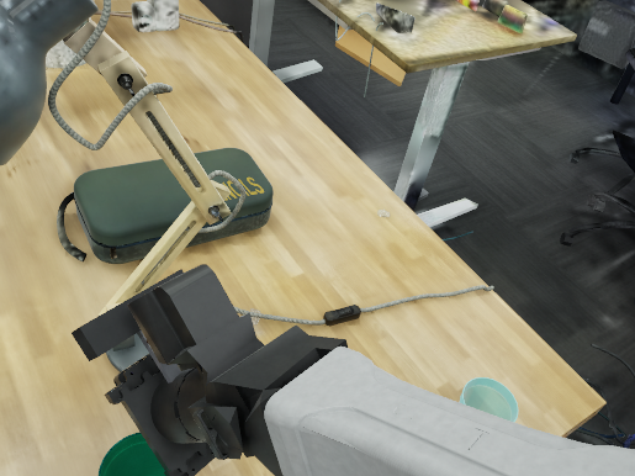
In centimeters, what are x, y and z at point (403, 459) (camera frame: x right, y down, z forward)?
(3.7, 9.4, 24.8)

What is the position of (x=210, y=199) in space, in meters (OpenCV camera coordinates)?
(-0.126, -0.046, 0.692)

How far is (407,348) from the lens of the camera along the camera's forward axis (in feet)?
2.949

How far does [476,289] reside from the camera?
39.45 inches

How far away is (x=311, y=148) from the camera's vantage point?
1.245 meters

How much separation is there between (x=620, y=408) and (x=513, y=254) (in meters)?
0.672

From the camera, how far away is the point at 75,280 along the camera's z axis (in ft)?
2.922

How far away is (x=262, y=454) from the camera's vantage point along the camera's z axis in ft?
1.071

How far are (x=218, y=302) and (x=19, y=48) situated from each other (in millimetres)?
275

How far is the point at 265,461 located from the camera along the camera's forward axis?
0.327 meters

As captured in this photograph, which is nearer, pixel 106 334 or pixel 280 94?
pixel 106 334

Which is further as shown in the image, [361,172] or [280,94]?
[280,94]

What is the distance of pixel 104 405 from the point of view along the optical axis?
2.476 ft

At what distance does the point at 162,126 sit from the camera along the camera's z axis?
0.598 meters

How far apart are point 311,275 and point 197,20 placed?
0.947 m

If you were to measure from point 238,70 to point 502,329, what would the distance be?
2.906ft

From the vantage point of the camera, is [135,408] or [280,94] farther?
[280,94]
